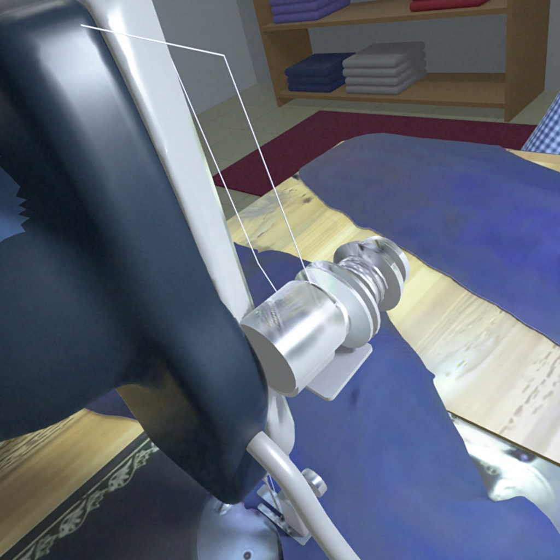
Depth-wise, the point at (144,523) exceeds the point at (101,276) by 5.3 inches.
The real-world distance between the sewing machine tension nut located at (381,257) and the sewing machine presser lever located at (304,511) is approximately 2.5 inches.
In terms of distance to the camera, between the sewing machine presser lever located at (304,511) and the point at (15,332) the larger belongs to the sewing machine presser lever located at (304,511).
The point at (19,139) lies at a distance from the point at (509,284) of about 10.3 inches.
